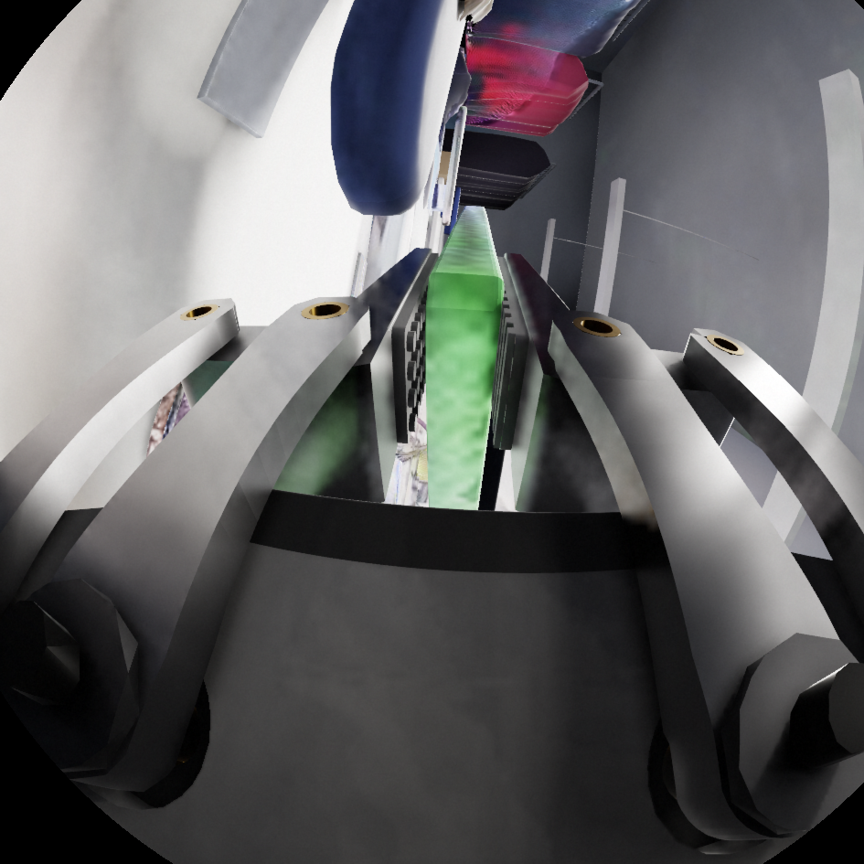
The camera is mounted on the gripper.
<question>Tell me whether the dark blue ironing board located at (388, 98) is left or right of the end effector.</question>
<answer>left</answer>
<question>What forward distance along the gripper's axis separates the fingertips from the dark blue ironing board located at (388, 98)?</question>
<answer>approx. 79 millimetres</answer>
